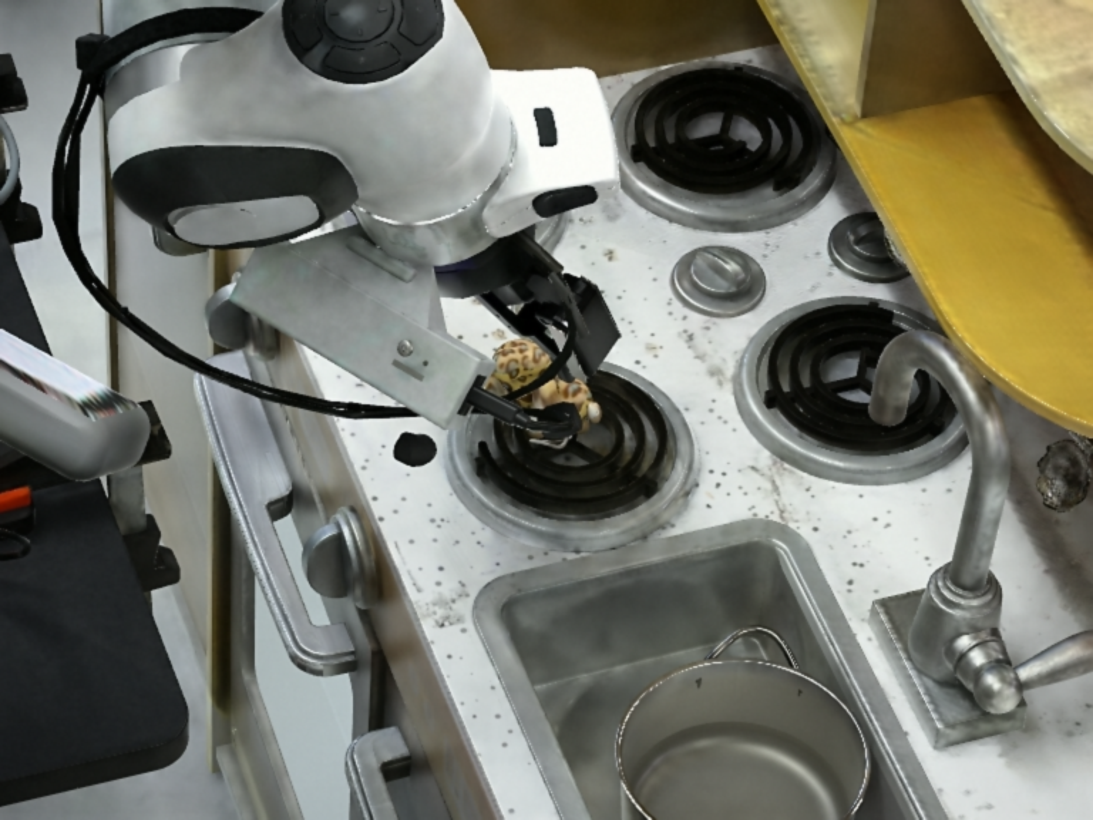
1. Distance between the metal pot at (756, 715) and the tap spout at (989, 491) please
About 0.21 m.
